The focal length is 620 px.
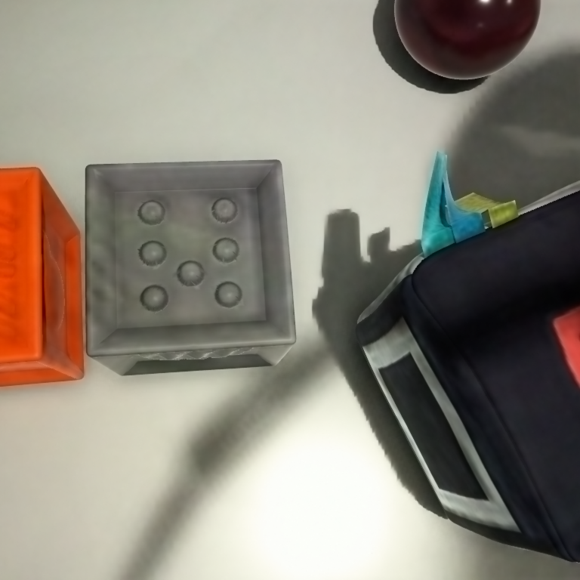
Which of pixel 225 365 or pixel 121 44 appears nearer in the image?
pixel 225 365

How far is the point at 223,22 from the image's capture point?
0.808 feet

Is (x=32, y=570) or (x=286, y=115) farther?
(x=286, y=115)

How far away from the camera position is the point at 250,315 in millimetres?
168

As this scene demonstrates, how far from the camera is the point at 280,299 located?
6.59 inches

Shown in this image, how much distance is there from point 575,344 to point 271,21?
177 mm

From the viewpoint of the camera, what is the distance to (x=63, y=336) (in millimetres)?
198

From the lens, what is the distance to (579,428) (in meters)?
0.138

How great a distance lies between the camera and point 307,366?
21.7 centimetres

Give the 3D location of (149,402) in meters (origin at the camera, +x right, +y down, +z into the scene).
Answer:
(-0.048, 0.038, 0.209)

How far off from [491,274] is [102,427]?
134 millimetres

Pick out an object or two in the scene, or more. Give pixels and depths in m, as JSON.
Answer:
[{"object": "grey building block", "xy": [203, 303], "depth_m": 0.168}]

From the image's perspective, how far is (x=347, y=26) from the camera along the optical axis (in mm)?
252

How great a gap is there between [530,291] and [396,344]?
0.126 ft

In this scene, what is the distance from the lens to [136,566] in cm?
19.6

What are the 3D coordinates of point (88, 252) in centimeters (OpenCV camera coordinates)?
(-5.3, -1.0, 16.3)

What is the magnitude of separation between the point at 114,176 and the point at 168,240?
0.076ft

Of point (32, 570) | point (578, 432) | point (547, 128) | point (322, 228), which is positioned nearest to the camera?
point (578, 432)
